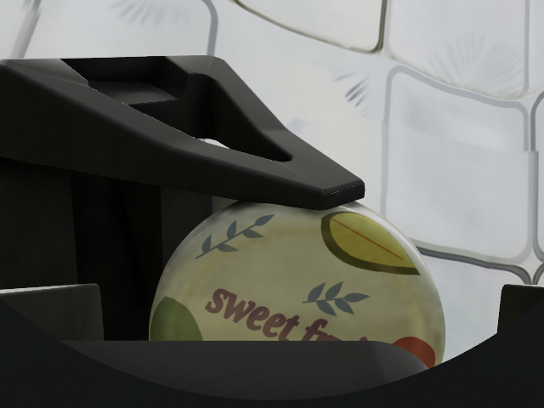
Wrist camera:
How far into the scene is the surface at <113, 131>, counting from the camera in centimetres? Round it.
12 cm
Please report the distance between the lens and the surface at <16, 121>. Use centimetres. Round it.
13 cm
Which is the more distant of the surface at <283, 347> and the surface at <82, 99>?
the surface at <82, 99>
